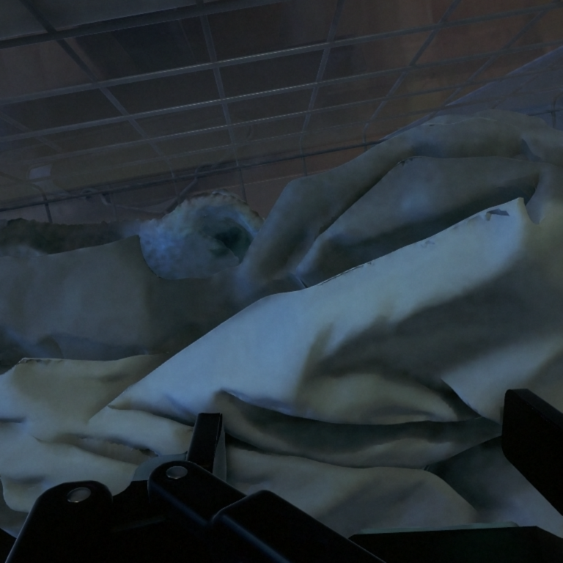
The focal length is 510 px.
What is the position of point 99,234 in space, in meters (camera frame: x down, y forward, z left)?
(-0.021, 0.229, 0.082)

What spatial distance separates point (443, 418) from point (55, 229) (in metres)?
0.192

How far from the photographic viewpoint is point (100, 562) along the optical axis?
0.097 m

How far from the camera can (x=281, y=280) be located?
0.184m

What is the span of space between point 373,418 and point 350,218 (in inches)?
2.46

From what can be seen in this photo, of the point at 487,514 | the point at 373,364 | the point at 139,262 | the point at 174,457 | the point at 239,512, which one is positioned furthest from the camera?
the point at 487,514

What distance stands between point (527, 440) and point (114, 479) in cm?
11.5

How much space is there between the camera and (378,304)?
0.134m

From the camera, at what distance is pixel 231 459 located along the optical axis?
0.147m

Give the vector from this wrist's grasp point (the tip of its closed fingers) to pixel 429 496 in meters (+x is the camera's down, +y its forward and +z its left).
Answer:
(0.038, 0.019, -0.029)

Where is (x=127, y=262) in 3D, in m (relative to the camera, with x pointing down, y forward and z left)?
(-0.006, 0.169, 0.051)

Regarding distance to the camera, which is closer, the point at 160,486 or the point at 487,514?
the point at 160,486

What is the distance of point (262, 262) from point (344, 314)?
54 mm

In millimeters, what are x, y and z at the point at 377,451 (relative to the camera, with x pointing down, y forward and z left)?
(55, 164, -31)

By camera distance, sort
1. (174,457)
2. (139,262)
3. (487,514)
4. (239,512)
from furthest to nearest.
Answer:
(487,514)
(139,262)
(174,457)
(239,512)

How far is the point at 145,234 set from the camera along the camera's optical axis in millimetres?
213

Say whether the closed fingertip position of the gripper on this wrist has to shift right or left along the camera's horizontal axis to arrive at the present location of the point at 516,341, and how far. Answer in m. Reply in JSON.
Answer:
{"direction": "right", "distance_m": 0.050}

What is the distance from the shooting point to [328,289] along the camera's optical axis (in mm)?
143

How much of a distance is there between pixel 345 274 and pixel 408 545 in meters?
0.077

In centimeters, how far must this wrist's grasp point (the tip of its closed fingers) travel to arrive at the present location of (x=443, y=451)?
3.9

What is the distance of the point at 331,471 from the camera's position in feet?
0.513

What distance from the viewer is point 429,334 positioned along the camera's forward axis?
0.482ft

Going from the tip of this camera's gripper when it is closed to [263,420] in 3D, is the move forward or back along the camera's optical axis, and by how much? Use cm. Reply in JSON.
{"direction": "back", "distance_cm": 2.0}

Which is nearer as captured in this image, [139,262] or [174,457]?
[174,457]

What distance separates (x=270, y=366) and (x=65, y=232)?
0.153 m

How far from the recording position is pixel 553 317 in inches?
6.29

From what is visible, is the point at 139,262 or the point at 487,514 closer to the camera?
the point at 139,262
